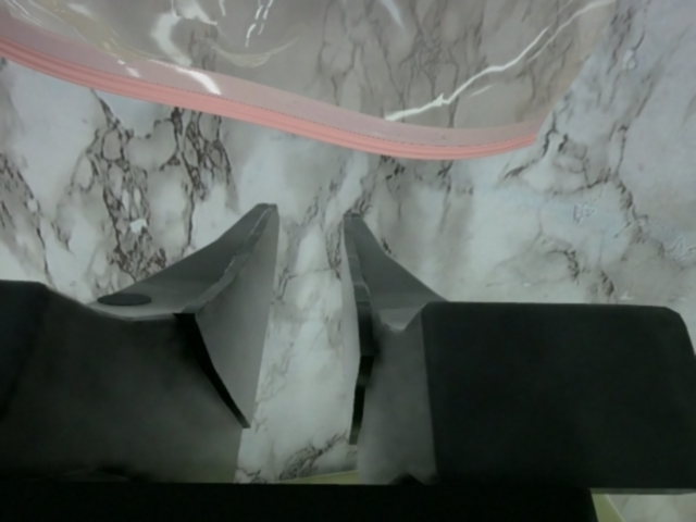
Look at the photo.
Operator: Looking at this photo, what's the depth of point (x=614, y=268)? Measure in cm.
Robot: 21.9 centimeters
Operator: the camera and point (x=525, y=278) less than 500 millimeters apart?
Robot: Yes
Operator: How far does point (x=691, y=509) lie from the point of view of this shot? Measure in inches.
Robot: 10.5 inches
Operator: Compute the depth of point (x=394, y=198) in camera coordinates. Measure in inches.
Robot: 8.3 inches
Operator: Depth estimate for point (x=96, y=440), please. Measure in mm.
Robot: 45 millimeters
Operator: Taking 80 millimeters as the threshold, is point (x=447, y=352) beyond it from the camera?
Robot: No
